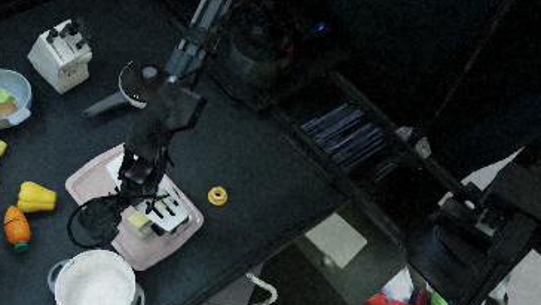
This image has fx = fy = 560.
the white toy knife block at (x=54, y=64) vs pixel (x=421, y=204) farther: pixel (x=421, y=204)
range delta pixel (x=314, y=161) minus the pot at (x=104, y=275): 194 mm
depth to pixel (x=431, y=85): 1054 mm
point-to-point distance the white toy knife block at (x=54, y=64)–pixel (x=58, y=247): 331 mm
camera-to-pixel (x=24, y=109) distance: 972 mm
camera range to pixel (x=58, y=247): 902 mm
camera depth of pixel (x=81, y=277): 878 mm
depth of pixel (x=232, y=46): 1084 mm
